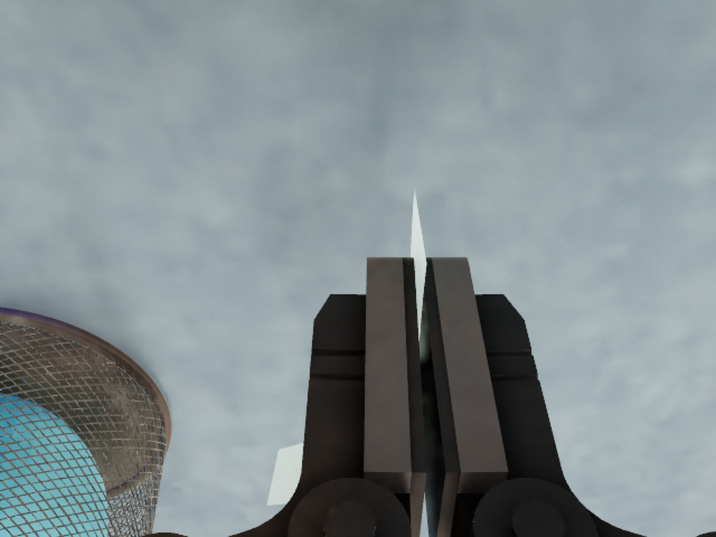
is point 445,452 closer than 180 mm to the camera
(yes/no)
yes
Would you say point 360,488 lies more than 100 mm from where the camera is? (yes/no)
no
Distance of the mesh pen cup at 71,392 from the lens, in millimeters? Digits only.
185
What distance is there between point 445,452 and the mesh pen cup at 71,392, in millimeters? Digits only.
132
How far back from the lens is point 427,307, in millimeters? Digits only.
98
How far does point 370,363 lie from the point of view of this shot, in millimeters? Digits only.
91
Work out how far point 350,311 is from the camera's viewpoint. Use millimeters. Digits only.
103
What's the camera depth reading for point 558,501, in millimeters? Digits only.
76
